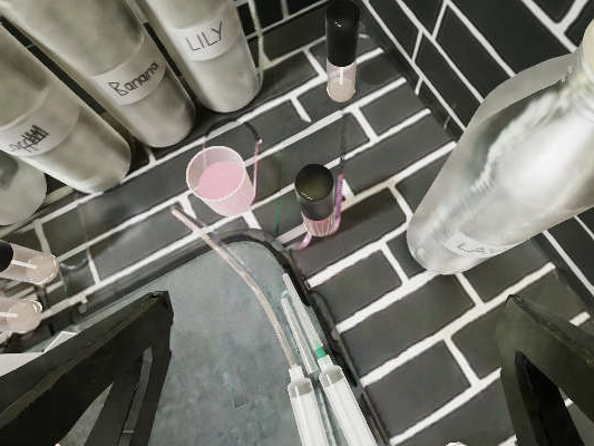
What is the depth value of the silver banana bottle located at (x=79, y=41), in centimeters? 22.6
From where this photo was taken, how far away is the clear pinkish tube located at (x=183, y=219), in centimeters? 32.3
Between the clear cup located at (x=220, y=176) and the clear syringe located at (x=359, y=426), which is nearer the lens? clear syringe
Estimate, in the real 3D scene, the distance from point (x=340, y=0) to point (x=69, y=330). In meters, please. 0.321
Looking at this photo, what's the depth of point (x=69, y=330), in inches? 12.1
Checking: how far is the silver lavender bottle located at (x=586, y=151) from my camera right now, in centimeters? 12.2
